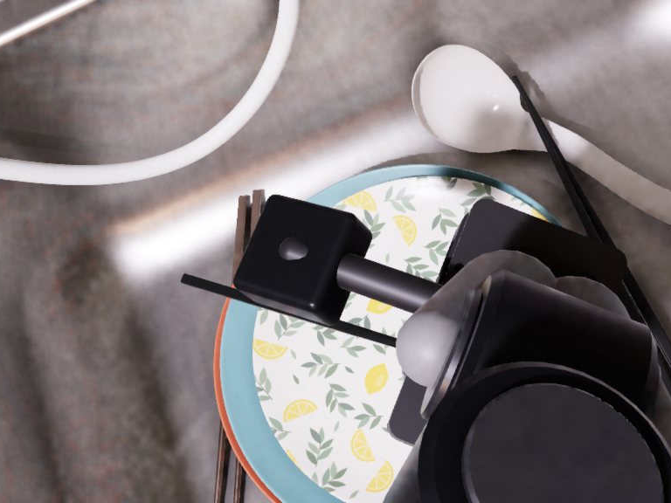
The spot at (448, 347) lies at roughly 308 mm from the camera.
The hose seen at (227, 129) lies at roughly 605 mm from the camera.
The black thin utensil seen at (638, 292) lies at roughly 607 mm from the camera.
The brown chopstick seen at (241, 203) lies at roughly 686 mm from the camera.
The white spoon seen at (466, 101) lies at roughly 670 mm from the camera.
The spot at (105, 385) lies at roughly 675 mm from the camera.
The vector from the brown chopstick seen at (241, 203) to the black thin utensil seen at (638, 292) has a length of 250 mm.
